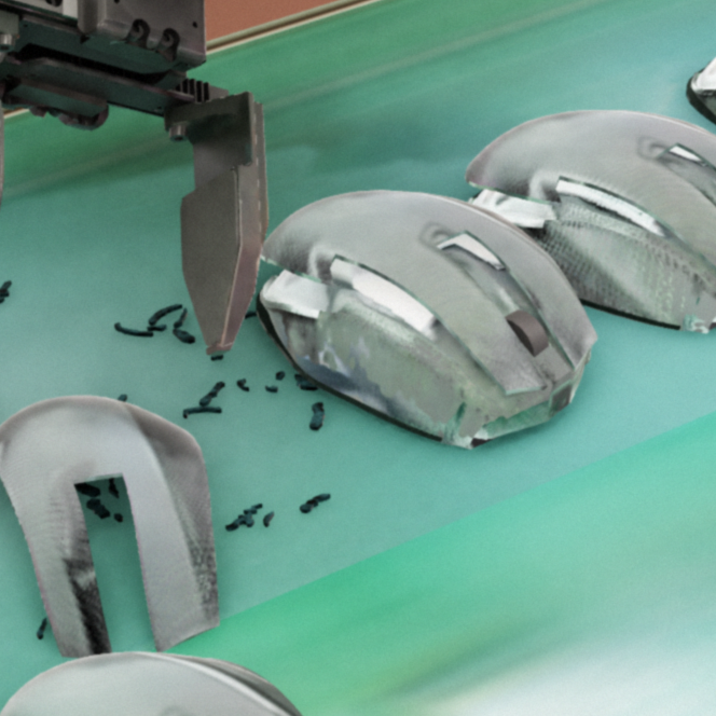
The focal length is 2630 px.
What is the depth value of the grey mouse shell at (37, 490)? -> Roughly 742 mm
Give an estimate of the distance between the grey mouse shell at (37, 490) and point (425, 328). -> Roughly 132 mm
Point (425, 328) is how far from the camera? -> Roughly 797 mm
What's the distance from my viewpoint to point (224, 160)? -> Roughly 762 mm
